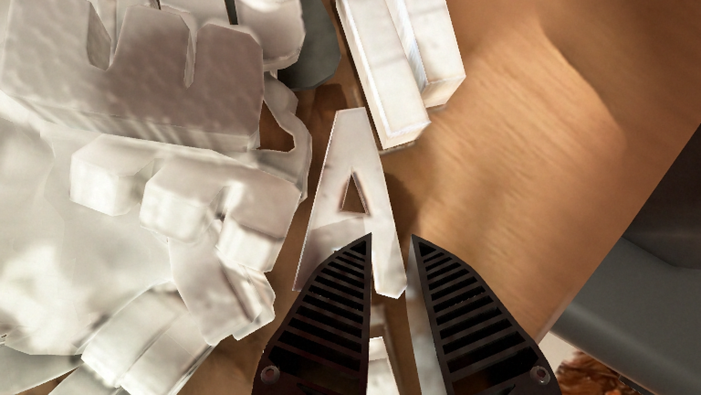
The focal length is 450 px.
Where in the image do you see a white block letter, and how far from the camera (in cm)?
(355, 143), 13.4 cm

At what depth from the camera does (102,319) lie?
142 mm

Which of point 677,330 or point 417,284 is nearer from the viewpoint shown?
point 417,284

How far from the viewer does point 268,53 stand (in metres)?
0.144

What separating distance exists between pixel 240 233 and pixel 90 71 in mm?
55

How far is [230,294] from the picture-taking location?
129 mm

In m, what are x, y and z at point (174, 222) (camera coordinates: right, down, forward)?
(-0.049, 0.007, 0.125)

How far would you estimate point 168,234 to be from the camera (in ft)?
0.417

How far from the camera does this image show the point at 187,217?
0.405 ft

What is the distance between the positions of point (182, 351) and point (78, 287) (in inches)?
1.47

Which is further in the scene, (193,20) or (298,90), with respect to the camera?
(298,90)

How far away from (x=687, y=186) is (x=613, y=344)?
0.237 metres

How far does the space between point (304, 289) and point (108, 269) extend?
68 millimetres

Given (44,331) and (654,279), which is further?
(654,279)

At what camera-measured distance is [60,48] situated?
0.356 feet

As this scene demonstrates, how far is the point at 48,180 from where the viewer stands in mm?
122

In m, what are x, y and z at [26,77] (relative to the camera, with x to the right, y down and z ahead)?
(-0.077, -0.029, 0.106)

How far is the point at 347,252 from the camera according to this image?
11.8cm
